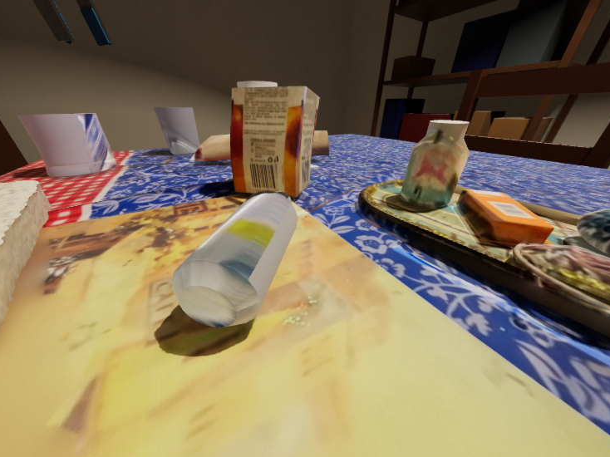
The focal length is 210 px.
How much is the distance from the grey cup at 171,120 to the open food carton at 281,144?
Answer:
35 cm
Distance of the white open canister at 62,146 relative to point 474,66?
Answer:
181 cm
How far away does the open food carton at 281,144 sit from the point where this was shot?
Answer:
20 cm
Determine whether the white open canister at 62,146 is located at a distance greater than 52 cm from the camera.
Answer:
no
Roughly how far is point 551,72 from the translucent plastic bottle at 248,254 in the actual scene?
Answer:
94 cm
